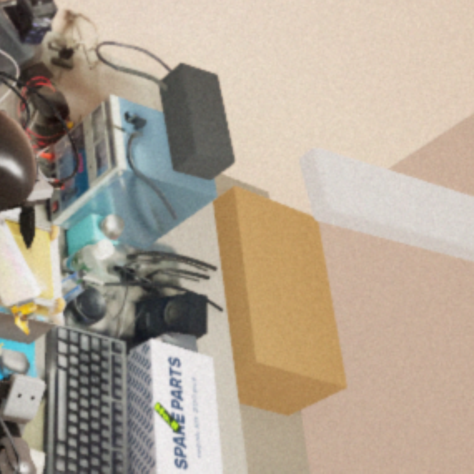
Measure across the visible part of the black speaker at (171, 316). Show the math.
True span ≈ 12.6 cm
Edges: (134, 320), (207, 314)
Span in pixels = √((207 − 134)² + (320 − 314)²) = 73 px
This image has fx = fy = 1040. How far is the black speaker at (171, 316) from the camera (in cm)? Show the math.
Depth = focal length × true span / span in pixels = 1040 × 12.6 / 73 = 179.5 cm
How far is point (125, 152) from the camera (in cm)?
167.6
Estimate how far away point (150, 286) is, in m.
1.853
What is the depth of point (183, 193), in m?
1.736
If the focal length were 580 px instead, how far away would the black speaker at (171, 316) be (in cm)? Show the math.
Depth = focal length × true span / span in pixels = 580 × 12.6 / 73 = 100.1 cm
